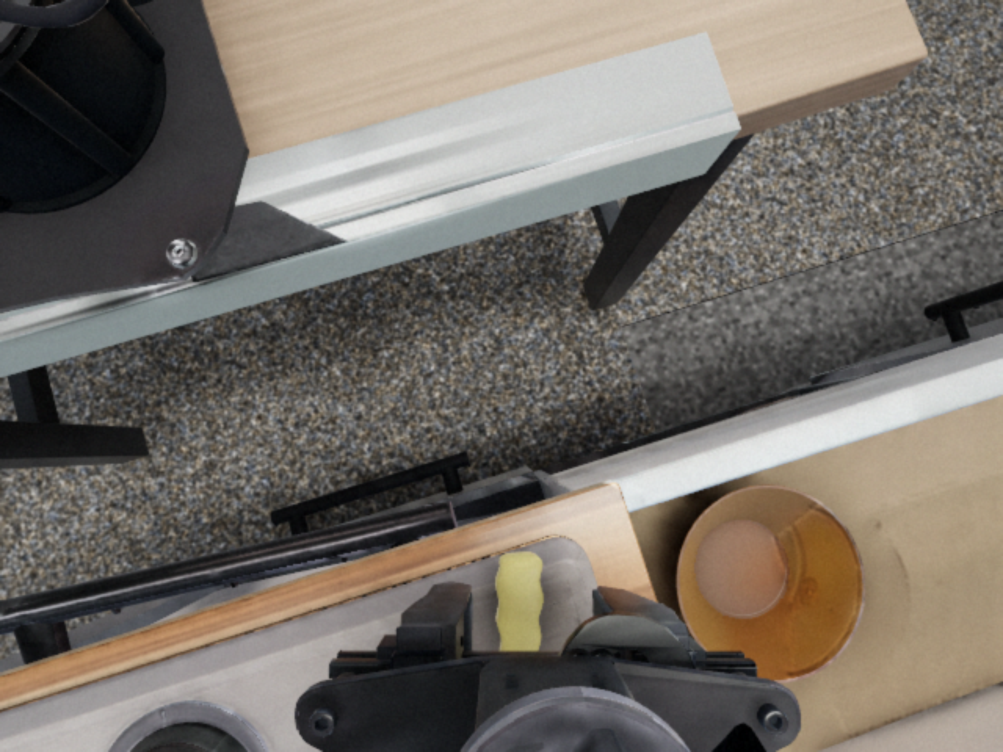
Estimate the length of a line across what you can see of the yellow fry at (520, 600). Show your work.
Real size ≈ 1.4 cm
Edge pixels: (498, 600), (543, 600)
Size in the image = 543 - 498 = 45 px
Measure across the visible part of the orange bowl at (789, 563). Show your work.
Real size ≈ 8.6 cm
Edge pixels: (684, 537), (860, 622)
Size in the image = √((860 - 684)² + (622 - 537)²) = 195 px
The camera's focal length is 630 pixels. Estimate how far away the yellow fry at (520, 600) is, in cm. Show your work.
Distance from the camera = focal length · real size / size in the image = 630 · 1.4 / 45 = 19.6 cm
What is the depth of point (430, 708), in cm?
12.7
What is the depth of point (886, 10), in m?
0.247
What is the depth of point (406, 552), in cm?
22.2
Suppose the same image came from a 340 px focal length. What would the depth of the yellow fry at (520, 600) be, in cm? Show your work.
Distance from the camera = focal length · real size / size in the image = 340 · 1.4 / 45 = 10.6 cm
